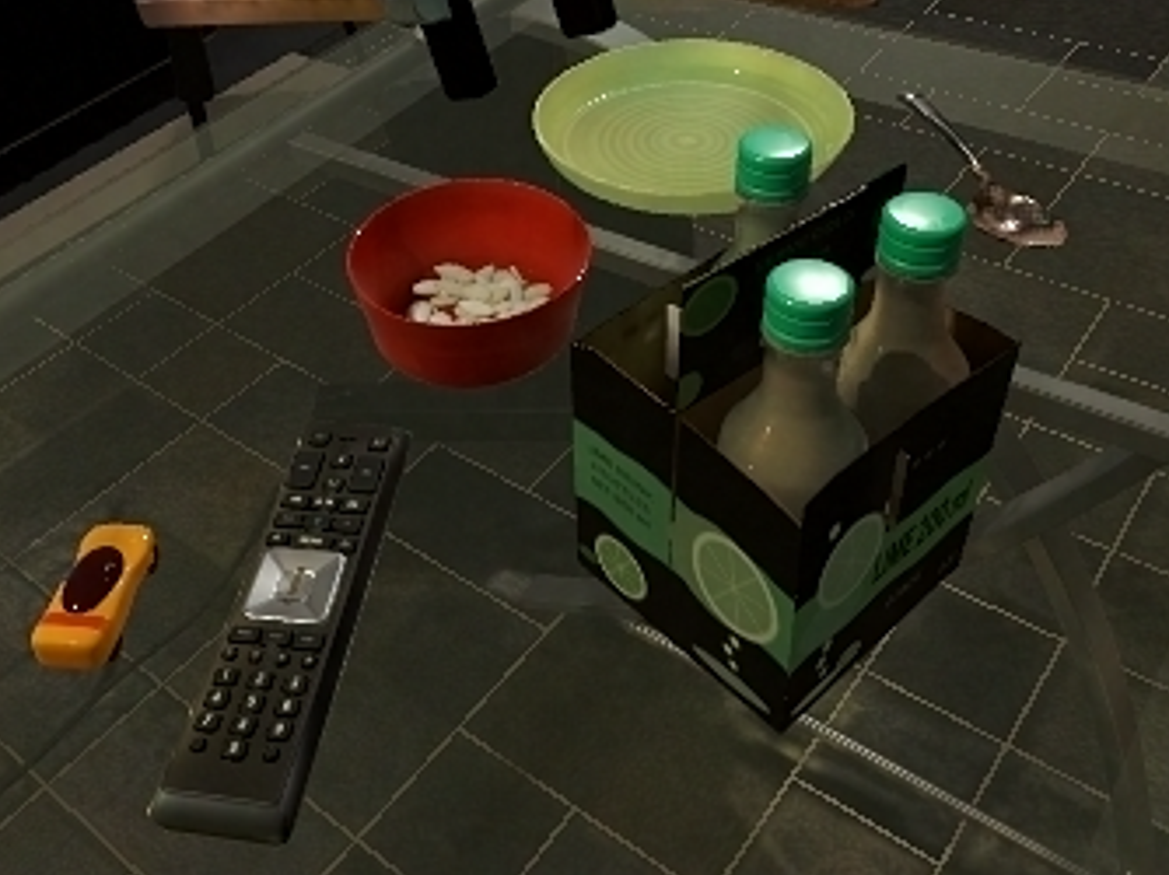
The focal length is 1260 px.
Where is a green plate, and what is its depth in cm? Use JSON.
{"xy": [687, 124], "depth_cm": 78.0}
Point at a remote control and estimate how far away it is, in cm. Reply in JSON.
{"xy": [271, 761], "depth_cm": 42.0}
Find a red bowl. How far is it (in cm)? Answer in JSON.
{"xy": [537, 236], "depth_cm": 65.2}
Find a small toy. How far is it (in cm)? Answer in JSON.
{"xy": [89, 617], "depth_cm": 48.5}
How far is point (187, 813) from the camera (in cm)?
41.3
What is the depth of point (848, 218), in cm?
42.0
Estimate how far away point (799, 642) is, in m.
0.419
